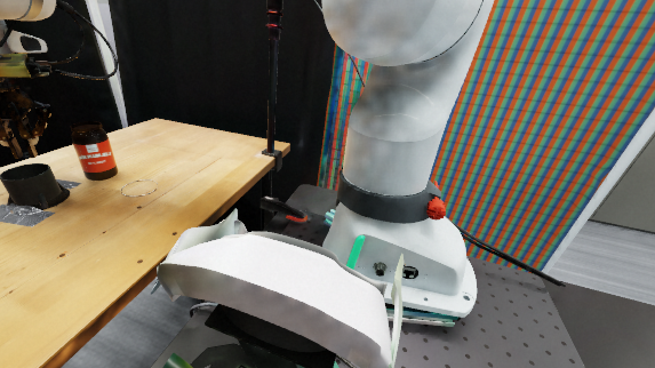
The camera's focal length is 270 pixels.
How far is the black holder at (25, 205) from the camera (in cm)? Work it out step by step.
Real size ≈ 14.0 cm
Opposite edges: (20, 225), (47, 164)
Size in pixels = √((47 − 20)² + (225 − 164)²) = 67 px
Depth = focal length × real size ÷ size in pixels = 270 × 14.0 ÷ 67 = 56.4 cm
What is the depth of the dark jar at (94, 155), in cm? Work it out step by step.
Real size ≈ 14.2 cm
Opposite edges: (84, 122), (103, 180)
Size in pixels = √((103 − 84)² + (180 − 122)²) = 61 px
Depth = focal length × real size ÷ size in pixels = 270 × 14.2 ÷ 61 = 62.9 cm
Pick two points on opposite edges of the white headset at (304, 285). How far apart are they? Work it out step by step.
Real size ≈ 18.7 cm
Opposite edges: (180, 235), (400, 325)
Size in pixels = √((400 − 180)² + (325 − 235)²) = 238 px
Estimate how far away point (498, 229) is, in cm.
110.0
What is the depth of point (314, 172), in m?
1.19
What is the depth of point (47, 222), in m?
0.53
